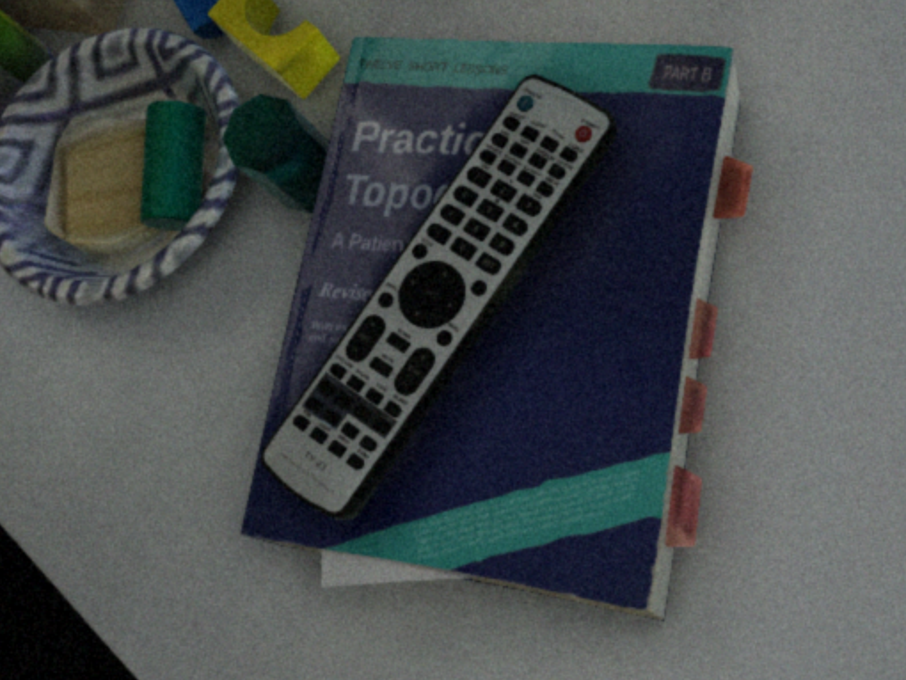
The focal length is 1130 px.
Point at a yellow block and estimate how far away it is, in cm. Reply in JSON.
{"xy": [299, 66], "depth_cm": 56.9}
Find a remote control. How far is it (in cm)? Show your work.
Pixel: (503, 199)
Endpoints: (298, 498), (579, 94)
Span in the image = sqrt((579 - 298)^2 + (498 - 94)^2) = 492 px
True span ≈ 20.6 cm
Depth = focal length * true span / span in the image = 1130 * 20.6 / 492 = 47.3 cm
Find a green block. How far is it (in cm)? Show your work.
Pixel: (183, 121)
Endpoints: (169, 230), (177, 101)
Span in the image = sqrt((177 - 169)^2 + (230 - 101)^2) = 129 px
True span ≈ 6.5 cm
Depth = focal length * true span / span in the image = 1130 * 6.5 / 129 = 56.9 cm
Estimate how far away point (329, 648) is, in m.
0.516
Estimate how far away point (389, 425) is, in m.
0.461
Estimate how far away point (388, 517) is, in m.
0.475
